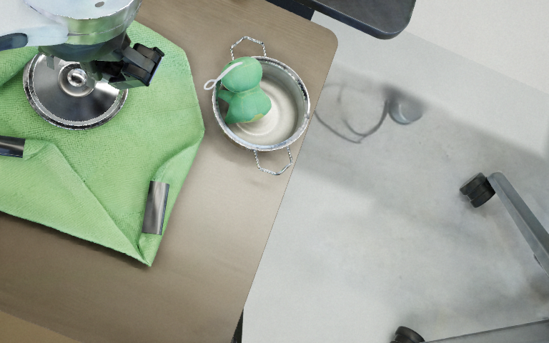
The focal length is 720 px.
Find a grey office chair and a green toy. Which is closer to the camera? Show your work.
Grey office chair: pixel (532, 231), depth ≈ 144.4 cm
Green toy: pixel (244, 71), depth ≈ 68.8 cm
Compare the depths: 68.8 < 144.4
Answer: green toy
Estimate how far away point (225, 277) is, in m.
0.69
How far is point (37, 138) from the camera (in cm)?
67.5
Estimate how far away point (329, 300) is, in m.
1.44
